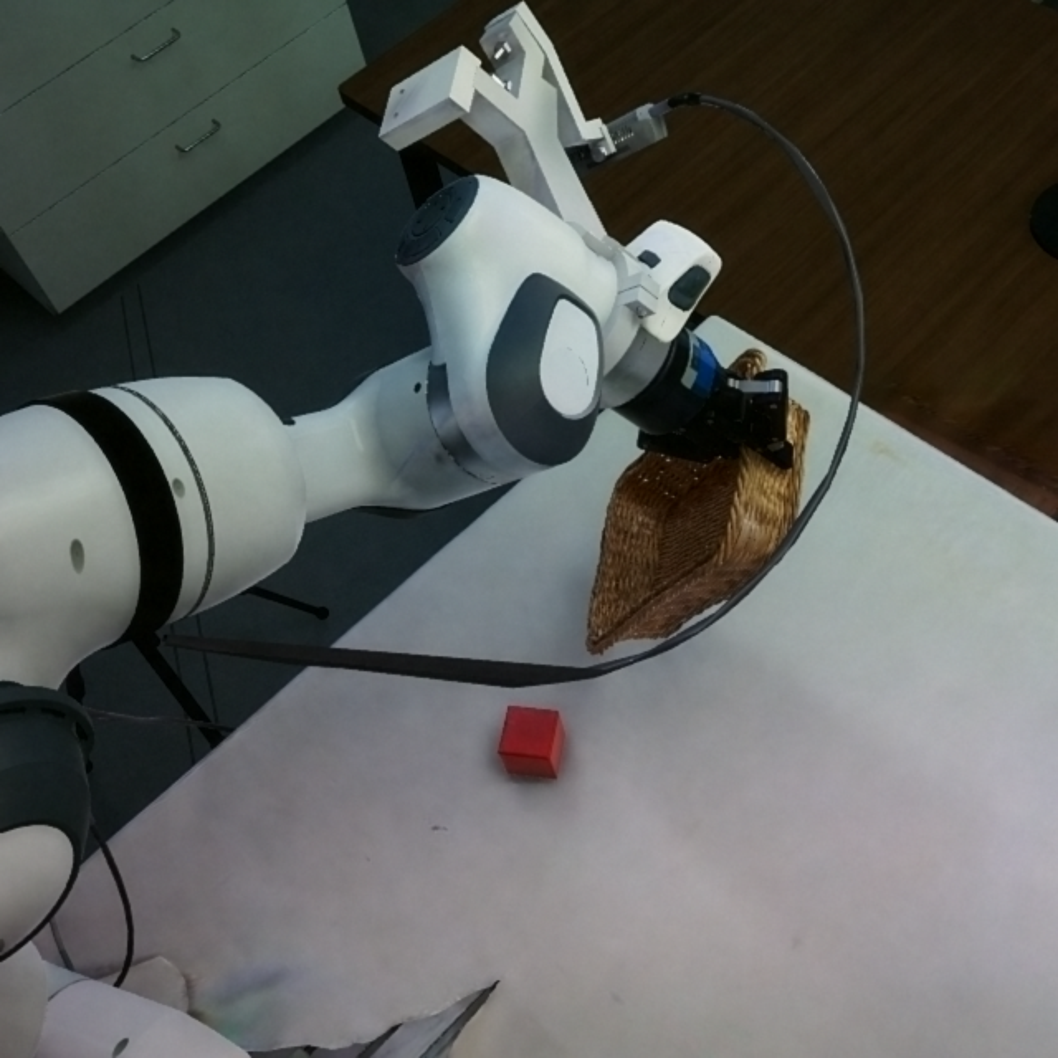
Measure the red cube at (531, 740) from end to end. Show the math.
True span: about 6.7 cm
Endpoints: (527, 776), (535, 709)
Span in pixels = sqrt((535 - 527)^2 + (776 - 709)^2) = 67 px
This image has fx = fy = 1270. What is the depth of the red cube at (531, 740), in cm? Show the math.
Depth = focal length * true span / span in pixels = 1270 * 6.7 / 67 = 127.0 cm
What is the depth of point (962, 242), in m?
1.532
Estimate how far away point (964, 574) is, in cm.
125.7
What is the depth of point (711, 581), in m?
0.991
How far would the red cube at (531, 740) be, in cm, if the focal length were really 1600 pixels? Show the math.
Depth = focal length * true span / span in pixels = 1600 * 6.7 / 67 = 160.0 cm
